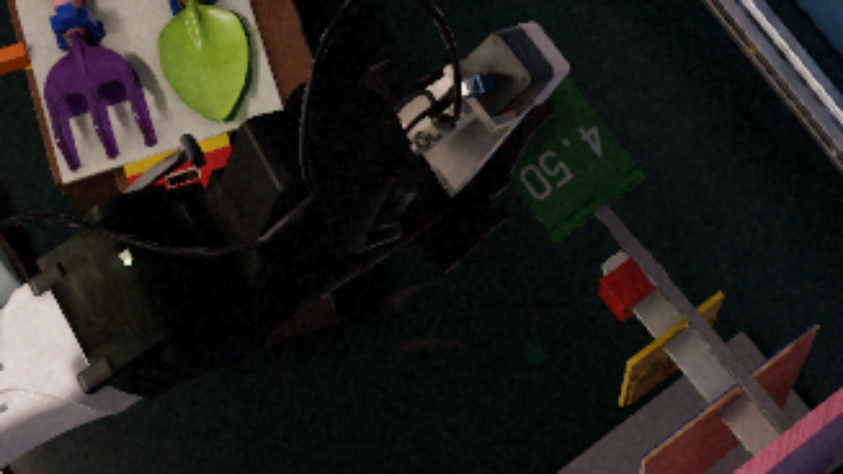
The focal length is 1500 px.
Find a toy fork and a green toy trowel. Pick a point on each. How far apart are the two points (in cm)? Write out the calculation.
Toy fork: at (86, 68), depth: about 117.4 cm
Green toy trowel: at (192, 39), depth: about 119.7 cm
Offset across the image: about 8.2 cm
Depth offset = 119.7 - 117.4 = 2.3 cm
Straight-line distance = sqrt(offset across the image^2 + depth offset^2) = sqrt(8.2^2 + 2.3^2) = 8.5 cm
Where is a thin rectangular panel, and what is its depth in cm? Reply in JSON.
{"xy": [674, 459], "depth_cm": 90.9}
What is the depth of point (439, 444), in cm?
118.8
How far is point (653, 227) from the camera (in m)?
1.24
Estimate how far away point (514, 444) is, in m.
1.19
